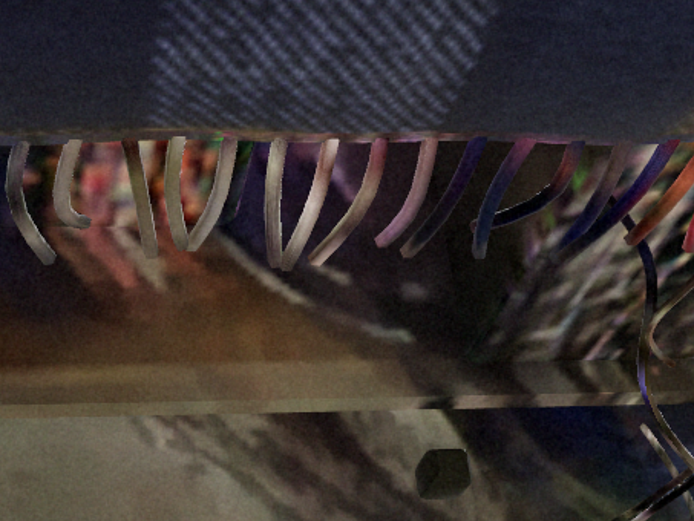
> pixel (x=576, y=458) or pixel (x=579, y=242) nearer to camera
pixel (x=579, y=242)
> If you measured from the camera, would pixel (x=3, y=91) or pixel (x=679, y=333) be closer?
pixel (x=3, y=91)
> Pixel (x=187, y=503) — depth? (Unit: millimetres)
1083
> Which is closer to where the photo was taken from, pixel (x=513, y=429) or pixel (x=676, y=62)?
pixel (x=676, y=62)
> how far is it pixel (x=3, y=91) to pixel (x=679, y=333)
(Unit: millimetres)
456
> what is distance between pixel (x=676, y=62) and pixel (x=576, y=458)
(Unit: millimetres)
897
